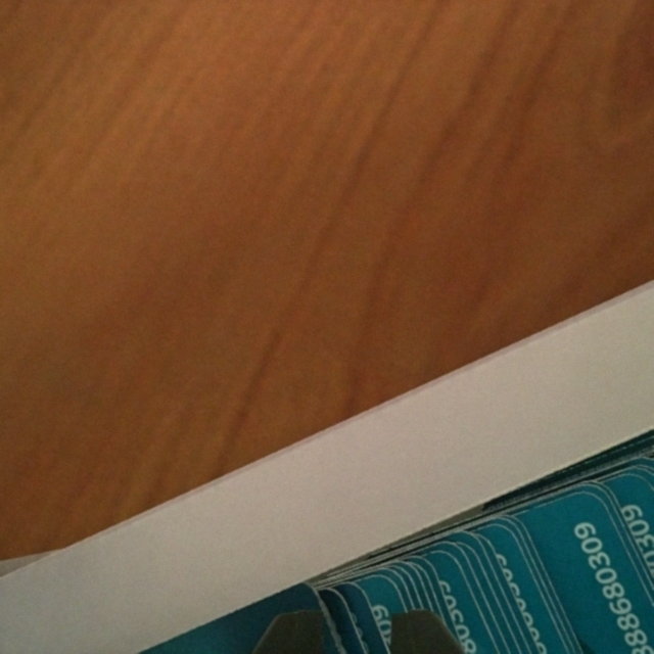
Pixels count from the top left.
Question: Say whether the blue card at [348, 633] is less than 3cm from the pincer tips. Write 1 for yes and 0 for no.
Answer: 1

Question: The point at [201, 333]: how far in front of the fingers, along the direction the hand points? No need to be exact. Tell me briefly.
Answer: Roughly 6cm ahead of the tips.

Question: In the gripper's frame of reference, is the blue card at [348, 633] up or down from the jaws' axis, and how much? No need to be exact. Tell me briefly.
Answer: It's 1cm down in the gripper's frame.

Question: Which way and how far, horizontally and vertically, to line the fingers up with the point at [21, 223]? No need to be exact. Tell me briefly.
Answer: 7cm left and 3cm up in the gripper frame.

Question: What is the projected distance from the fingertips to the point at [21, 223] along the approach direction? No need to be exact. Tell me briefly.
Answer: It's 8cm.

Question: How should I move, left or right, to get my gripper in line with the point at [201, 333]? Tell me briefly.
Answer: For the point at [201, 333], it's left.

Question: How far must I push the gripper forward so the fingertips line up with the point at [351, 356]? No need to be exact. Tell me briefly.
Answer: Something like 6cm.

